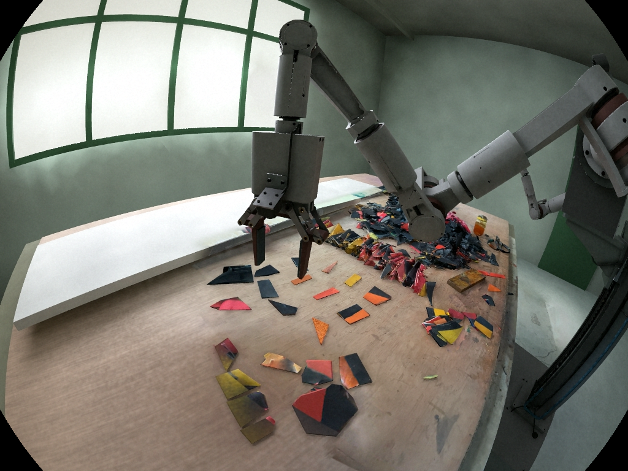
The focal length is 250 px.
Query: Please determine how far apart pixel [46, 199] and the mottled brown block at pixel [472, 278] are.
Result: Roughly 96 inches.
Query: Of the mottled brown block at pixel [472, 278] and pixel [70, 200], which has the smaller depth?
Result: The mottled brown block at pixel [472, 278].
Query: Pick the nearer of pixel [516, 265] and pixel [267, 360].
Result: Pixel [267, 360].
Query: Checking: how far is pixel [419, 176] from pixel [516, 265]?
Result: Roughly 30 inches.
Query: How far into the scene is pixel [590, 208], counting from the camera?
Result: Roughly 12 inches.
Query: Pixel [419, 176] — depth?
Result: Roughly 17 inches.
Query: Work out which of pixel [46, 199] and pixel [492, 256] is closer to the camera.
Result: Pixel [492, 256].
